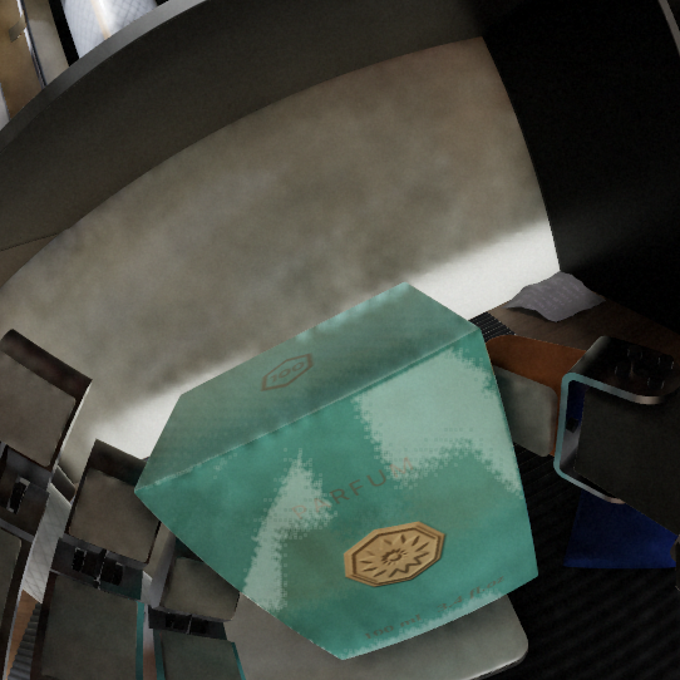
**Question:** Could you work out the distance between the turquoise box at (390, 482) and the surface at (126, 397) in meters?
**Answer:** 0.493 metres

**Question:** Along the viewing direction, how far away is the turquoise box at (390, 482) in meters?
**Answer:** 0.092 metres

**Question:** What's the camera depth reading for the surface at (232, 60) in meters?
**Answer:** 0.194 metres

